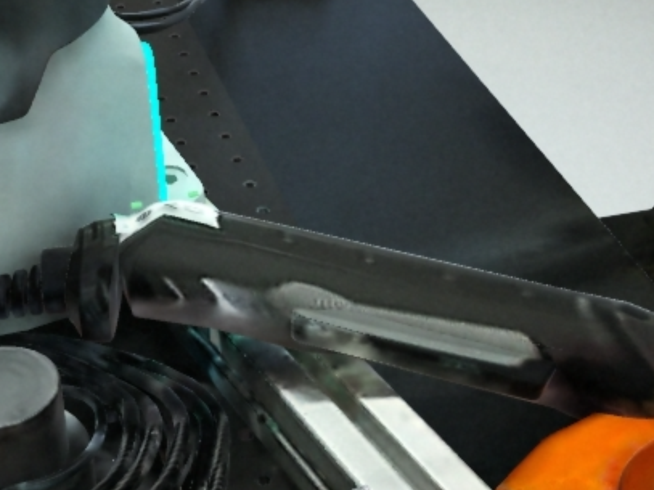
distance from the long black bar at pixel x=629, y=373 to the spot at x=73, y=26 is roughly 0.25 metres
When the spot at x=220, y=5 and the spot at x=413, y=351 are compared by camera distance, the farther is the spot at x=220, y=5.
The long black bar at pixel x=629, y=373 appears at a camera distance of 0.48 metres.
